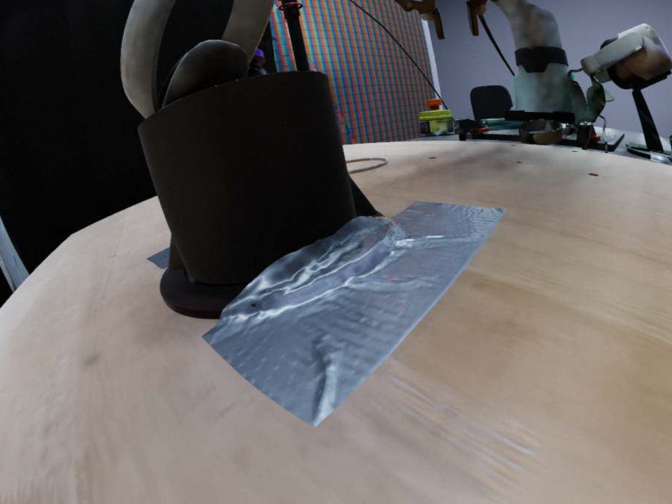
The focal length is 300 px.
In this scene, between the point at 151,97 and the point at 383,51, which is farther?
the point at 383,51

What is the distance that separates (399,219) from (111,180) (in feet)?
2.298

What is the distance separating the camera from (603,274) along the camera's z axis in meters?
0.067

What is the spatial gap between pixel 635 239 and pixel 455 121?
477 mm

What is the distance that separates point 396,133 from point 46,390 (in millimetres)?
1421

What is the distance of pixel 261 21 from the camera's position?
11.8 centimetres

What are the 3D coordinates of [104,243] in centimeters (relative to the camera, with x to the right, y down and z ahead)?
(-24.3, -1.1, 25.4)

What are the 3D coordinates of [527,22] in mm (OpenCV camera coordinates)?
(378, -461, 396)

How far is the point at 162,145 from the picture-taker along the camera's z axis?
8.1cm

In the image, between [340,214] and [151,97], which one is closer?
[151,97]

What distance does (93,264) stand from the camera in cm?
18.9

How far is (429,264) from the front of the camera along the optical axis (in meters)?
0.094

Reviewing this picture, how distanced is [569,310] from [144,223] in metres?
0.355

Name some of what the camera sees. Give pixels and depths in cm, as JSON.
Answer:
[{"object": "emergency stop button", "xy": [438, 118], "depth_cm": 65.2}, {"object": "black holder", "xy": [287, 184], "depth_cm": 9.0}, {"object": "silver tape strip", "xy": [391, 272], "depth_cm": 9.5}, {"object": "tape roll", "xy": [526, 137], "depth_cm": 40.6}, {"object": "white vr headset", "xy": [625, 71], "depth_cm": 25.3}]

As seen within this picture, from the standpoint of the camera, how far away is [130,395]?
0.060m

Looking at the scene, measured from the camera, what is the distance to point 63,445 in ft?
0.141

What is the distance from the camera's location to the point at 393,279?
0.090 meters

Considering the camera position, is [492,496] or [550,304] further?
[550,304]
